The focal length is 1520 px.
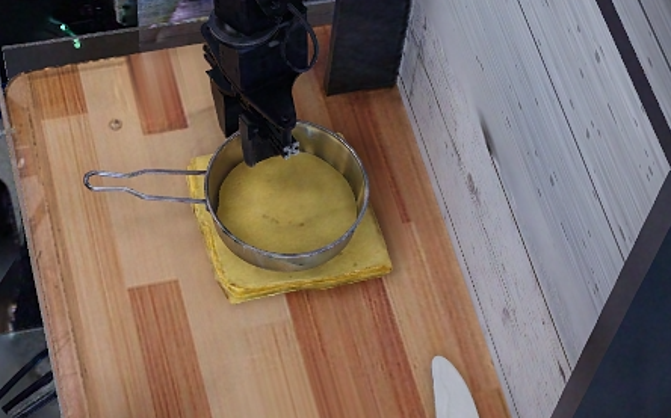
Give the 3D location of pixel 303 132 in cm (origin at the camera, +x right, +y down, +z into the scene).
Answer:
(-2.0, -4.8, 95.4)

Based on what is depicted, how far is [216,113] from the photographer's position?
951 millimetres

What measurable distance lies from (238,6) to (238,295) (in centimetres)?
18.0

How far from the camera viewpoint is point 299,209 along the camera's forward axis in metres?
0.95

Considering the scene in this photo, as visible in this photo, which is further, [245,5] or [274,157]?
[274,157]

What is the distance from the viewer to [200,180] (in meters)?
0.95

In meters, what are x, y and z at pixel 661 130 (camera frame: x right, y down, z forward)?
(0.108, -0.026, 0.506)

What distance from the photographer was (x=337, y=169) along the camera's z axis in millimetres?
964

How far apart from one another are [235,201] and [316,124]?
70 mm

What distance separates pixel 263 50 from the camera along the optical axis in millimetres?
876

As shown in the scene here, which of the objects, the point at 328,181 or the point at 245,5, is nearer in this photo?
the point at 245,5

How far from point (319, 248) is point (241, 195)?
2.44 inches

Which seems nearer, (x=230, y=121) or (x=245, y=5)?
(x=245, y=5)

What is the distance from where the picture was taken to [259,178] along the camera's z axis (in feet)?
3.14

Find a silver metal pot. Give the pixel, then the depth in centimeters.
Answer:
(318,145), 96.0 centimeters

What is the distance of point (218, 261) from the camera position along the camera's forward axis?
925 millimetres

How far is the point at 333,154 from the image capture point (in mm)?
958

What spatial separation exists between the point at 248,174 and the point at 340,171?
0.06 meters
